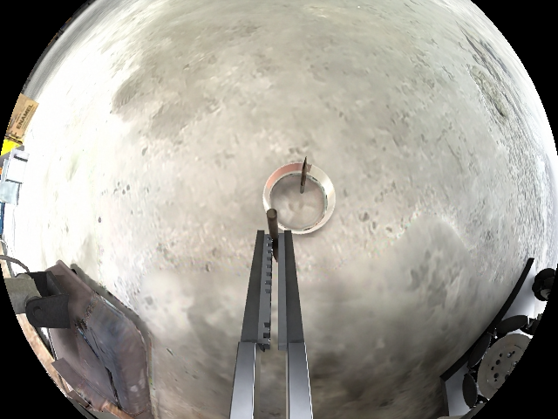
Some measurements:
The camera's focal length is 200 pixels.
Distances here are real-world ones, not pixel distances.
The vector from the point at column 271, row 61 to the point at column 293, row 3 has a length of 232 mm.
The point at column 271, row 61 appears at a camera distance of 234 mm.
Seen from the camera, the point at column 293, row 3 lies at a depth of 254 mm.
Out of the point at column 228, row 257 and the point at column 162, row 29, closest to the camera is the point at column 228, row 257.
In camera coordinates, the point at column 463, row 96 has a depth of 211 mm.
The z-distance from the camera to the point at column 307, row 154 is 216 mm.
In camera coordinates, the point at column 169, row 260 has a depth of 214 mm.
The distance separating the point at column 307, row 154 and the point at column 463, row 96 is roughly 361 mm.
